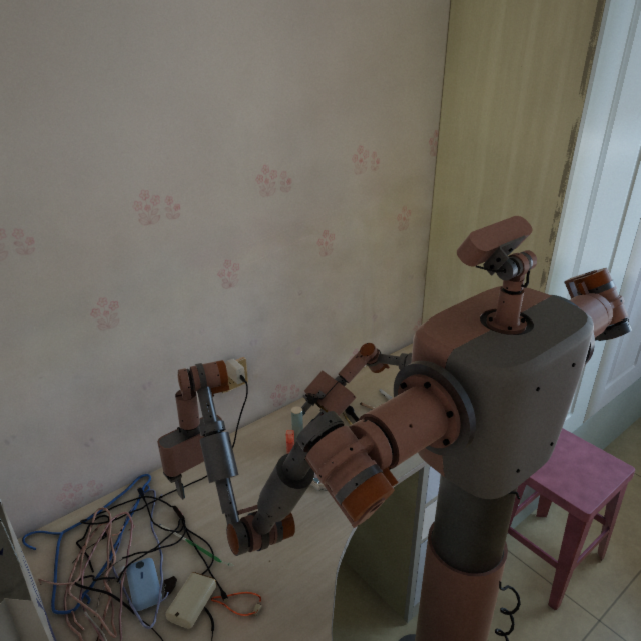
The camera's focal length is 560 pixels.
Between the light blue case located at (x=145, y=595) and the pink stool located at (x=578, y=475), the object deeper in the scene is the pink stool.
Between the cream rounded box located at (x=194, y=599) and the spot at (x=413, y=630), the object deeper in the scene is the spot at (x=413, y=630).
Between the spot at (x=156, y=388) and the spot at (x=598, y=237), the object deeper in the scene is the spot at (x=598, y=237).
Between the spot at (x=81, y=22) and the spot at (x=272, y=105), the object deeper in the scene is the spot at (x=272, y=105).
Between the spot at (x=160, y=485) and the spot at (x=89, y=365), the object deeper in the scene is the spot at (x=160, y=485).
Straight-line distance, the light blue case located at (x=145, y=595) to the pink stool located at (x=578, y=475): 1.4m.
